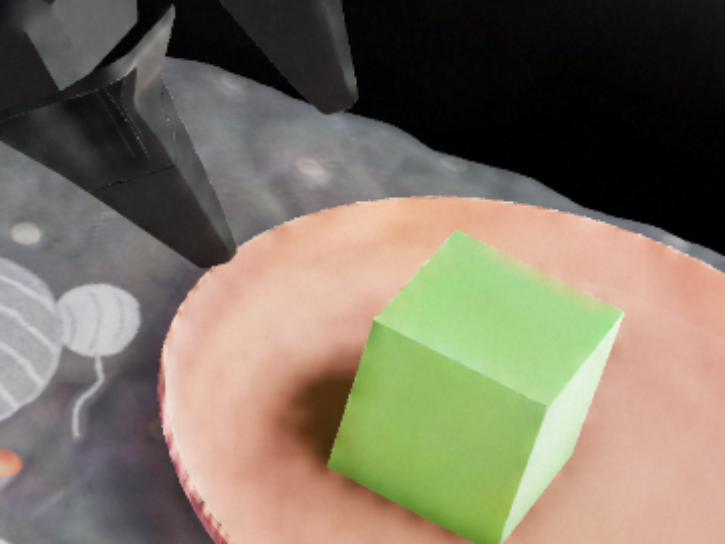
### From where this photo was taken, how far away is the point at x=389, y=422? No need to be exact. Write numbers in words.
Eighty-six centimetres.

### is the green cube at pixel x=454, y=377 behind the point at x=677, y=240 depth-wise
No.

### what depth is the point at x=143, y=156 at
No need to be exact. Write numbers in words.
Eighty-two centimetres.

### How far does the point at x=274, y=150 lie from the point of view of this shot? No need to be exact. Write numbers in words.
Ninety-eight centimetres.

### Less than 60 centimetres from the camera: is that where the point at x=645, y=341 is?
No.

